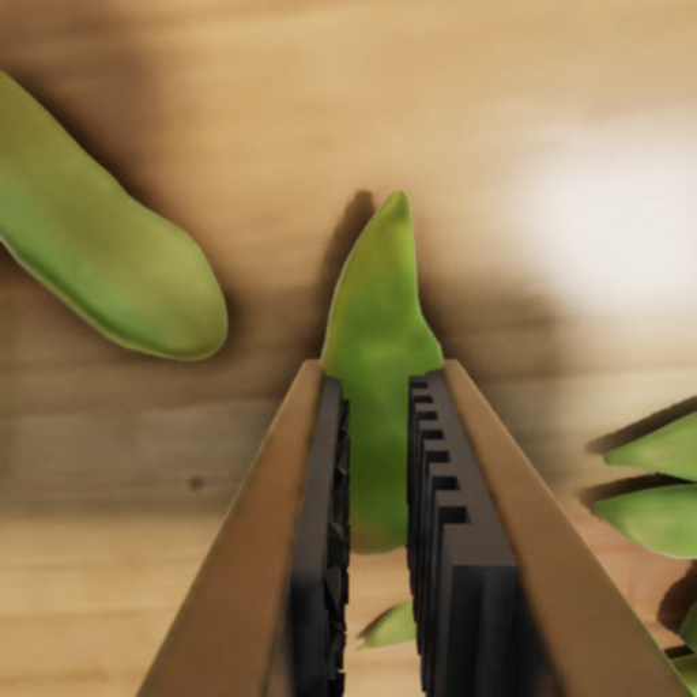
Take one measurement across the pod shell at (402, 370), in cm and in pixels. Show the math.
Real size ≈ 1.3 cm
Edge pixels: (341, 380), (443, 364)
Size in the image = √((443 − 341)² + (380 − 364)²) = 103 px
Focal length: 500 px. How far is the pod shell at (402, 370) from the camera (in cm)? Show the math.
Distance = focal length × real size / size in the image = 500 × 1.3 / 103 = 6.3 cm
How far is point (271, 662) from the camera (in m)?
0.026
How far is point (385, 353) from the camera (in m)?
0.061
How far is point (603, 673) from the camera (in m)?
0.024
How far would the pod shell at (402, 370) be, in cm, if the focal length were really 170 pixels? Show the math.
Distance = focal length × real size / size in the image = 170 × 1.3 / 103 = 2.1 cm
